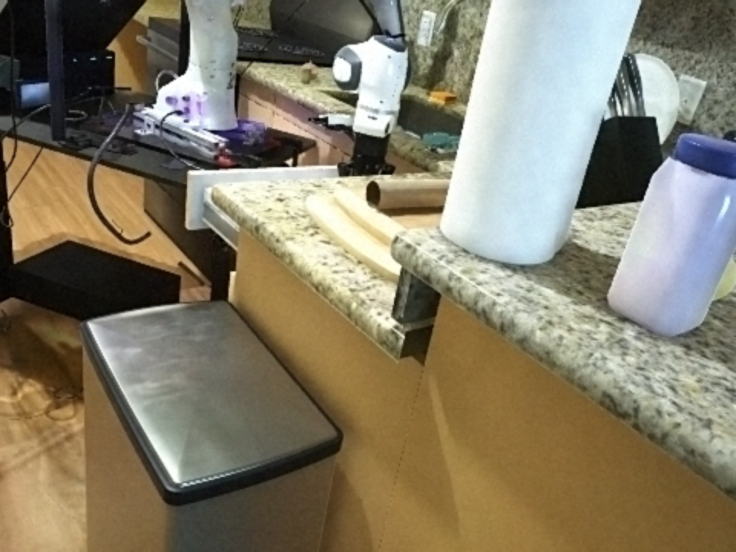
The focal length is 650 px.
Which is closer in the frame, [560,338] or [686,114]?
[560,338]

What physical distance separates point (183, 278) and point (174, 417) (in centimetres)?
176.8

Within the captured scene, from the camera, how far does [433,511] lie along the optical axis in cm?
80.3

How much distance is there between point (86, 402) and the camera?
1083 mm

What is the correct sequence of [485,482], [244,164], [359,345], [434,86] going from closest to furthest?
1. [485,482]
2. [359,345]
3. [244,164]
4. [434,86]

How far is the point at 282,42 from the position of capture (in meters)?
2.723

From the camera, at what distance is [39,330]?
6.909 ft

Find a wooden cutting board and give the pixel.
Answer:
(374, 258)

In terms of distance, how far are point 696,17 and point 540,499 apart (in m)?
1.393

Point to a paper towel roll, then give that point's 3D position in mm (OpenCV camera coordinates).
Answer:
(529,97), at (156, -172, 625)

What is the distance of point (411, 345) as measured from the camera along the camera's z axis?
81.6 cm

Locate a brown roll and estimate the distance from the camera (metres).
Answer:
(400, 195), 1.023 metres

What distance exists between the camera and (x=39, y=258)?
2.126 meters

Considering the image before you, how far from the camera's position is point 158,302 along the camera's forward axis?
2.097 m

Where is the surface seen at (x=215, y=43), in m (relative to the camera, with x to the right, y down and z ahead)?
(-0.355, -0.542, 1.535)

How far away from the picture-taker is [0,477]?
5.111ft

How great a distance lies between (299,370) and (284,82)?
1243 mm

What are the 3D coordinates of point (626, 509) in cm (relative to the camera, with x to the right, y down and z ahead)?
(23.2, 21.0, 57.8)

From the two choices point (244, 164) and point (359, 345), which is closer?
point (359, 345)

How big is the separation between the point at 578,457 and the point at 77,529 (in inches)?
49.47
